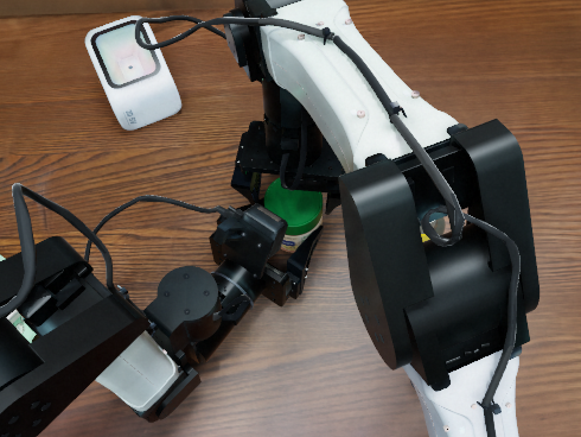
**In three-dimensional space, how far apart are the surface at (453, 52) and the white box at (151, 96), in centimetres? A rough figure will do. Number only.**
44

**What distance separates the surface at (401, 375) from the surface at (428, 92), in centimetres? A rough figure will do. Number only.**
40

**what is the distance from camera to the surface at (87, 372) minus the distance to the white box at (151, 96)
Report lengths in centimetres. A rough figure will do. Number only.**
-40

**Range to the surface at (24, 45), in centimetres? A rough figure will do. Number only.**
88

